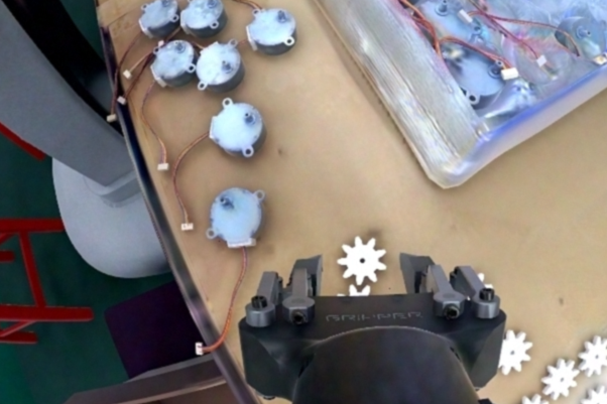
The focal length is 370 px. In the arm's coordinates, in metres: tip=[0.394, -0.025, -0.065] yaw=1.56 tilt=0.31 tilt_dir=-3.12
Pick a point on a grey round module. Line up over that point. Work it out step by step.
Grey round module: at (220, 61)
Going straight down, the gripper lands at: (359, 256)
Error right in the picture ≈ -0.104 m
Error up in the picture ≈ 0.146 m
Picture right, in the arm's axes = (cos(yaw), sin(yaw)) = (cos(1.56), sin(1.56)) = (0.011, 1.000)
Picture up, in the arm's axes = (-sin(yaw), cos(yaw)) = (-1.000, 0.011)
Move = error right · picture right + error up · picture up = -0.104 · (0.011, 1.000) + 0.146 · (-1.000, 0.011) = (-0.147, -0.102) m
Goal = tip + move = (0.394, -0.025) + (-0.147, -0.102) = (0.247, -0.127) m
Length of the move = √((-0.147)² + (-0.102)²) = 0.179 m
Already lined up (within 0.02 m)? 0.179 ≥ 0.02, so no
